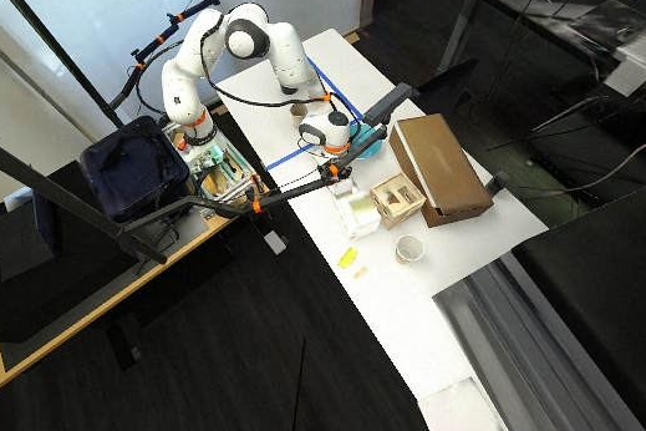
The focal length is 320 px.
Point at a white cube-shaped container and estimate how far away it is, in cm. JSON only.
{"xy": [349, 197], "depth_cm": 118.9}
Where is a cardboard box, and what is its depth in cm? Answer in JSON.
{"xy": [441, 176], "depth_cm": 118.1}
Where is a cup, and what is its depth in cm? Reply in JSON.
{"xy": [412, 243], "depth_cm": 115.1}
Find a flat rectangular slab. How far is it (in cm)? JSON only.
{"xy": [451, 419], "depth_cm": 95.3}
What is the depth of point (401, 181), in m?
1.202
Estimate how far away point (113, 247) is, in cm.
112.2
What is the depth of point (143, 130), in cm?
127.6
